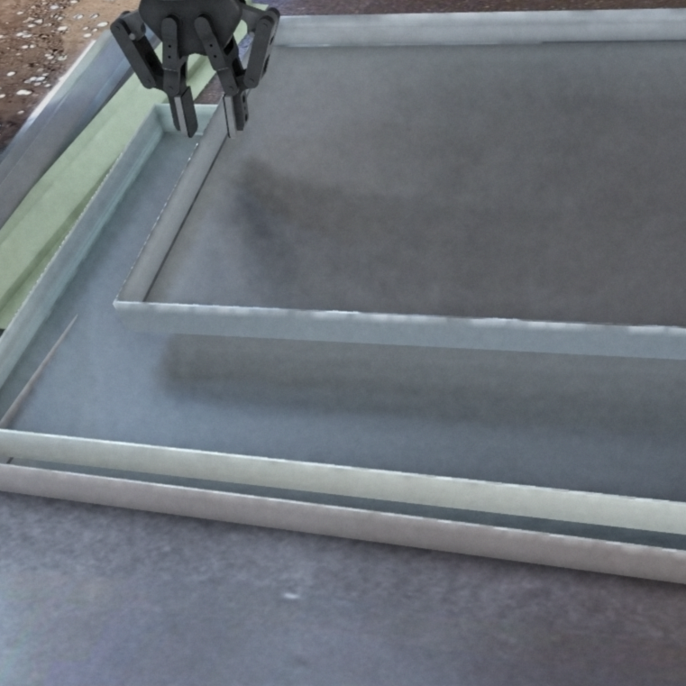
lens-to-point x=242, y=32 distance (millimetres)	1397
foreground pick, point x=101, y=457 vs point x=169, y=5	point x=101, y=457
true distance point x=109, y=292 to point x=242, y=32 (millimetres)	513
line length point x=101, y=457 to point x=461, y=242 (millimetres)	298
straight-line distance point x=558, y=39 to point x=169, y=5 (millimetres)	347
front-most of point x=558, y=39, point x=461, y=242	point x=461, y=242
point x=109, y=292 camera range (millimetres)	986
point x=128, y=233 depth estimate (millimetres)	1042
